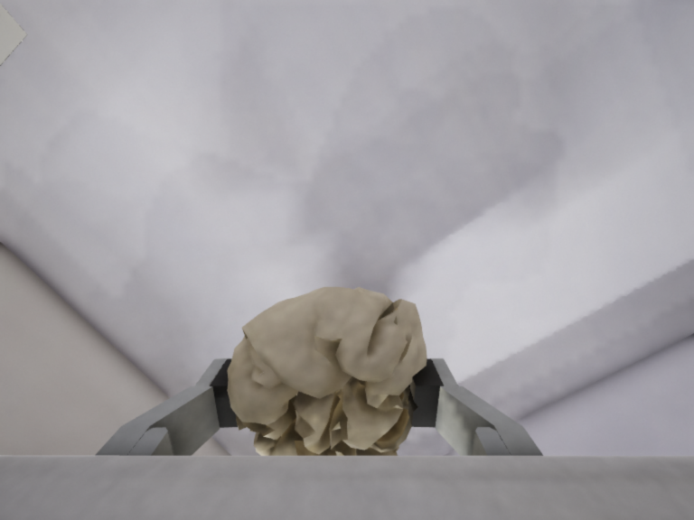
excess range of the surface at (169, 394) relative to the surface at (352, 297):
9.9 cm.
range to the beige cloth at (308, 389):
8.1 cm.
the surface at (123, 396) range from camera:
16.6 cm.
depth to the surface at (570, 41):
12.8 cm.
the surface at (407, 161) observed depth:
14.4 cm.
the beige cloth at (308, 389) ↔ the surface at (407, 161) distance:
11.7 cm.
